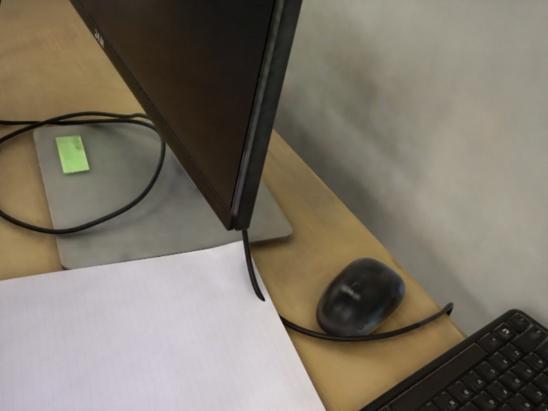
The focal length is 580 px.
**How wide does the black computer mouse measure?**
Somewhere near 6.2cm.

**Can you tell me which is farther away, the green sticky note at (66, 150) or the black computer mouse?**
The green sticky note sits farther back.

